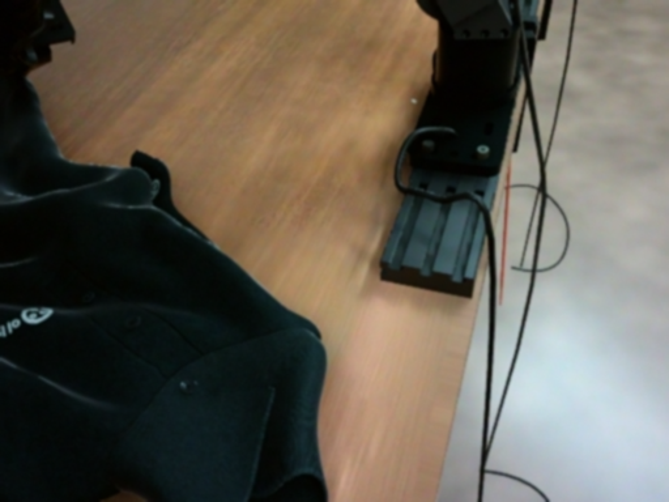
Say whether the spot at (x=289, y=22) is located less than 40cm from the camera that shot this.
A. No
B. Yes
A.
Camera-to-spot at (x=505, y=32) range?
A. 18.7cm
B. 40.6cm
C. 88.1cm
D. 191.3cm
B.
Straight-line distance, the spot at (x=167, y=42) to the spot at (x=289, y=22)?
A. 14.7cm
B. 22.8cm
C. 35.3cm
A.
I need to know: is the spot at (x=110, y=100) nearer the camera than the spot at (x=555, y=137) is?
A. No
B. Yes
B.
